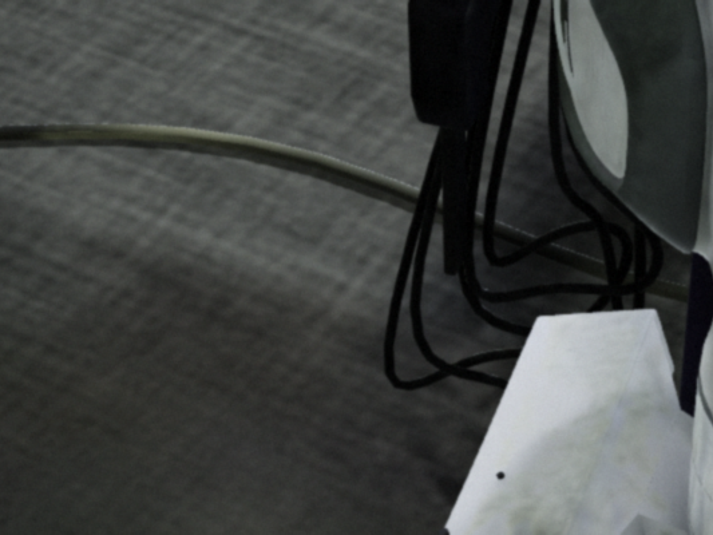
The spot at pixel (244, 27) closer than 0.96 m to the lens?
Nope.

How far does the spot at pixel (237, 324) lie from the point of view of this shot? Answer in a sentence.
From the viewpoint of this photo, the spot at pixel (237, 324) is 1.73 m away.

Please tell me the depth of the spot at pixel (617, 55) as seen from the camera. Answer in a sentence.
Measured from the camera, the spot at pixel (617, 55) is 0.57 m away.

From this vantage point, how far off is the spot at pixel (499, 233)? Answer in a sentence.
In this image, the depth of the spot at pixel (499, 233) is roughly 1.78 m.

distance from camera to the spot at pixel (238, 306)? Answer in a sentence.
The distance from the camera to the spot at pixel (238, 306) is 1.75 m.

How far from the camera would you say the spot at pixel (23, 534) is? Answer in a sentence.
Looking through the camera, the spot at pixel (23, 534) is about 1.59 m away.

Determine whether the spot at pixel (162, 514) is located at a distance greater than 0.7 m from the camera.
Yep.

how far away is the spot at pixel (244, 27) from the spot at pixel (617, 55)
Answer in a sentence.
The 3D distance between the spot at pixel (617, 55) and the spot at pixel (244, 27) comes to 1.44 m.

